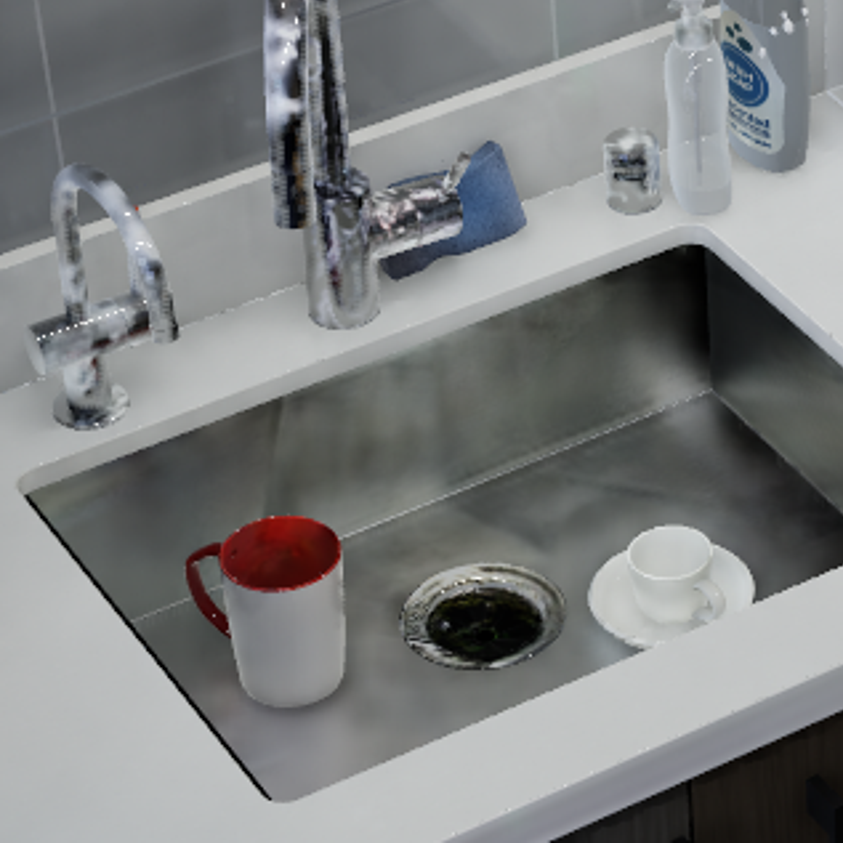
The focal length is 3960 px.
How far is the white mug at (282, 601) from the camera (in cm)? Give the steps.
Actual size ≈ 13.6 cm
Opposite edges: (243, 527), (331, 693)
Size in pixels = √((331 - 243)² + (693 - 527)²) = 188 px
Distance from the camera = focal length · actual size / size in pixels = 3960 · 13.6 / 188 = 286.5 cm
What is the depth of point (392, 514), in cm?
300.1
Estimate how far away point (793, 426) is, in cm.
302.1
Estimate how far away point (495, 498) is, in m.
3.020
